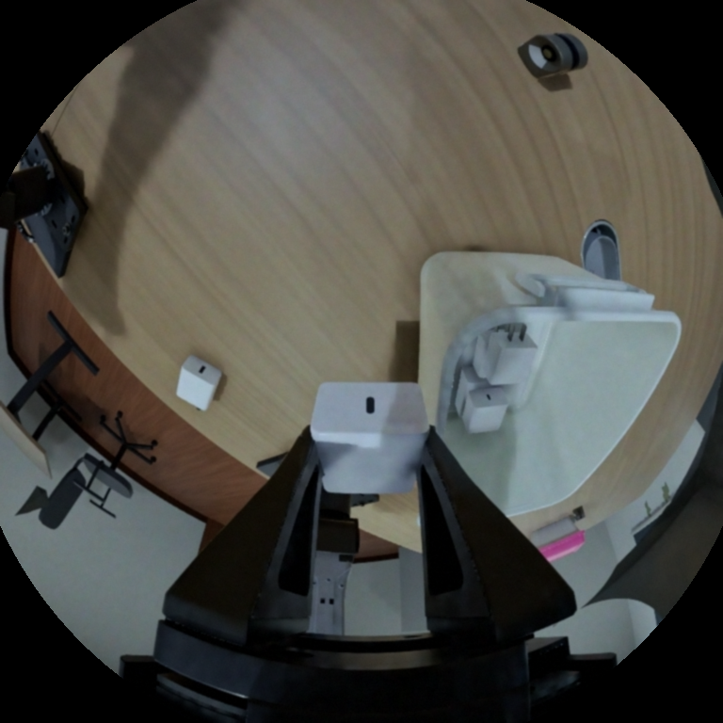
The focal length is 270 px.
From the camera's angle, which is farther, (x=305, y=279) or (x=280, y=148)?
(x=305, y=279)

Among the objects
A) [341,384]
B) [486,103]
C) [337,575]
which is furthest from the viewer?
[337,575]

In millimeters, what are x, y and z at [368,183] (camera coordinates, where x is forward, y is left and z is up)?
(184, -6, 140)

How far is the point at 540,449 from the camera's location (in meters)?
0.28

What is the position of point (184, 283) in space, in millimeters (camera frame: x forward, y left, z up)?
(234, 183, 80)

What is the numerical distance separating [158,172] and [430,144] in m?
0.24

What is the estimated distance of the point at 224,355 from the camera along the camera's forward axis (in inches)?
11.38

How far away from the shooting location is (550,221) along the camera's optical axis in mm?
189

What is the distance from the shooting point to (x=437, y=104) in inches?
5.48

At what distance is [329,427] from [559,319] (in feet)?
0.33

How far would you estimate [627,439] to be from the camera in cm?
42.8

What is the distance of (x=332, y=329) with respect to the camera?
26.8 cm

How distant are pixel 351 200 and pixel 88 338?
191.7cm

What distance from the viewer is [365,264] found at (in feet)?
0.74

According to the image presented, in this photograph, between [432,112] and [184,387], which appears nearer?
[432,112]

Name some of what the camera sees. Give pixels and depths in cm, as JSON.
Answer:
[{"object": "white charger", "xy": [370, 416], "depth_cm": 9.0}]

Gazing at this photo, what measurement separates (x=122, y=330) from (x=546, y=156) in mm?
513

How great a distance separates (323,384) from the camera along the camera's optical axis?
103mm
